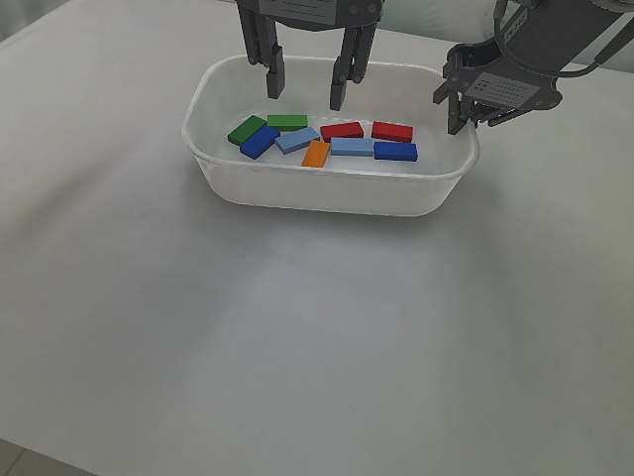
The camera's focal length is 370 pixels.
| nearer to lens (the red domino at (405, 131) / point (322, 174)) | point (322, 174) |
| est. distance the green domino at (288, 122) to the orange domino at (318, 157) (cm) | 6.1 |
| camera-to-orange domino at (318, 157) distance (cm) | 36.1 |
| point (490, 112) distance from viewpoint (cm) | 30.6 |
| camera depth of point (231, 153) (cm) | 37.1 |
